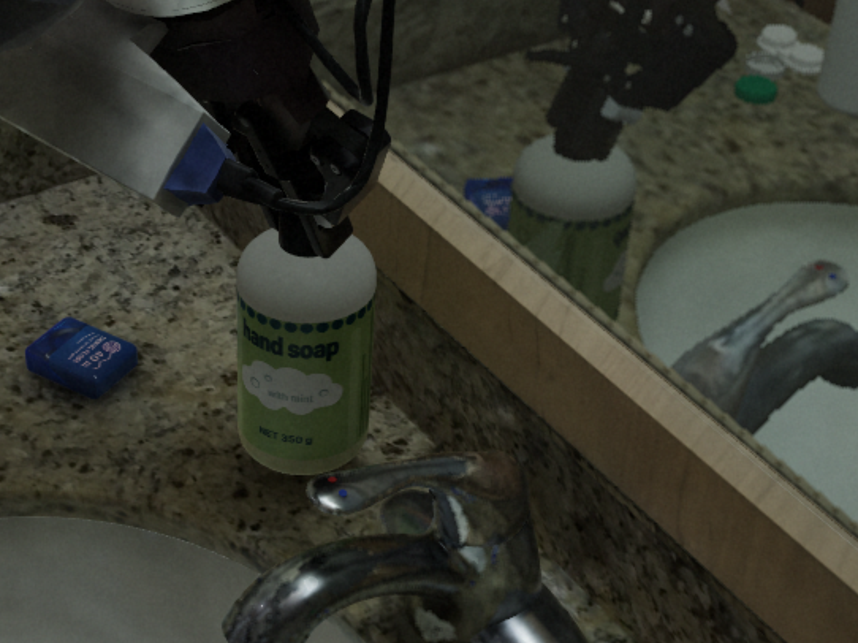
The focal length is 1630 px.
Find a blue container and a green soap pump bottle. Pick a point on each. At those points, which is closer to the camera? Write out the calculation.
Blue container: pixel (94, 368), depth ~ 89.4 cm
Green soap pump bottle: pixel (301, 395), depth ~ 79.5 cm
Depths: 79.5 < 89.4
Closer: green soap pump bottle
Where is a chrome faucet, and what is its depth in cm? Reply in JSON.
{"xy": [523, 629], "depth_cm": 76.9}
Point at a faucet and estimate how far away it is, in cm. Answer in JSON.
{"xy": [463, 498], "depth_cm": 72.3}
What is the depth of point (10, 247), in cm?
100.3
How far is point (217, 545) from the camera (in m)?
0.83
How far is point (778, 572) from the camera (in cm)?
68.3
